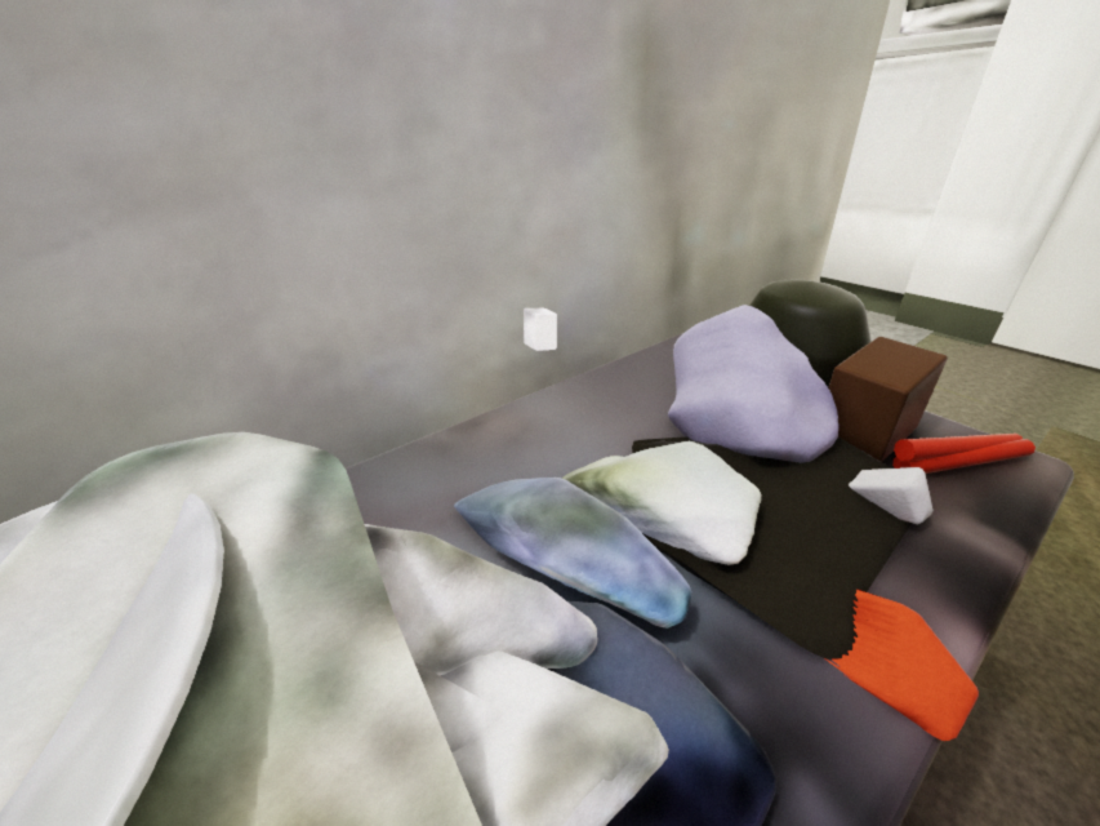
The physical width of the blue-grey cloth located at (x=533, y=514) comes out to 2.1 inches.
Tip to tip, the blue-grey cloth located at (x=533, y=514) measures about 6.0 inches.
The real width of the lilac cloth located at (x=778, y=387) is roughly 5.4 inches.
